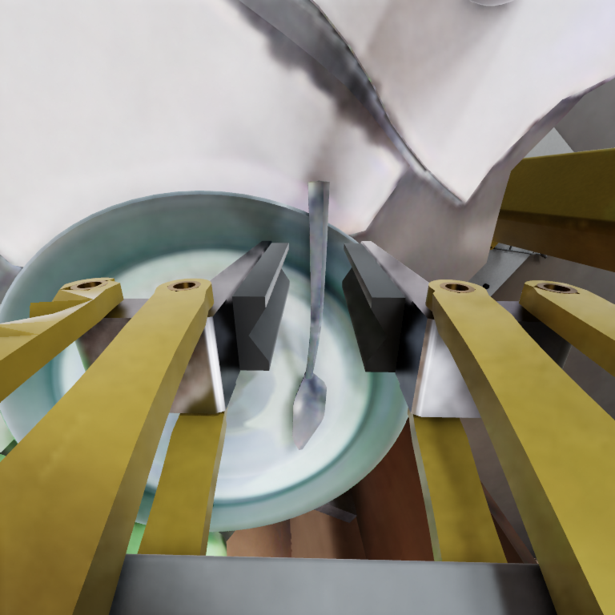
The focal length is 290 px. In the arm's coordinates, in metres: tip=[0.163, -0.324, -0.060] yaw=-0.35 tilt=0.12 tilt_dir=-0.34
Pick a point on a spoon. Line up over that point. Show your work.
Spoon: at (311, 383)
Where the gripper would land: (310, 255)
Offset right in the picture ≈ 0.003 m
Offset up in the picture ≈ -0.096 m
Picture right, in the arm's axes = (cos(yaw), sin(yaw)) = (cos(-0.35), sin(-0.35)) = (0.939, -0.343)
Picture up, in the arm's axes = (-sin(yaw), cos(yaw)) = (0.343, 0.939)
Move = offset right × picture right + offset up × picture up = 0.003 × (0.939, -0.343) + (-0.096) × (0.343, 0.939) = (-0.030, -0.091) m
New position = tip + move = (0.163, -0.324) + (-0.030, -0.091) = (0.133, -0.415) m
Length of the move = √((-0.030)² + (-0.091)²) = 0.096 m
Lined up already (within 0.02 m)? 0.096 ≥ 0.02, so no
